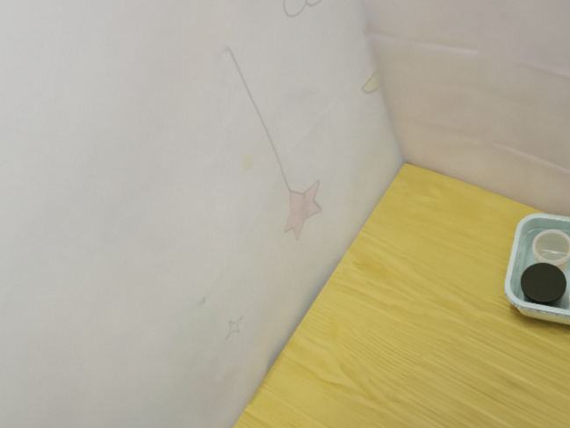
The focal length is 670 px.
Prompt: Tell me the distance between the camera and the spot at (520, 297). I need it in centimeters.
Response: 103.8 centimetres.

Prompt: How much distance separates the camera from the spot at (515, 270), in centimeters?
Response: Roughly 101.5 centimetres from the viewpoint.

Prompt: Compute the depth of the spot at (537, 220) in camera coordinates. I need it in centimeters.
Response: It's about 102.3 centimetres away.

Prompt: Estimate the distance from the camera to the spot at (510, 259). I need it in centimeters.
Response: 99.6 centimetres or so.

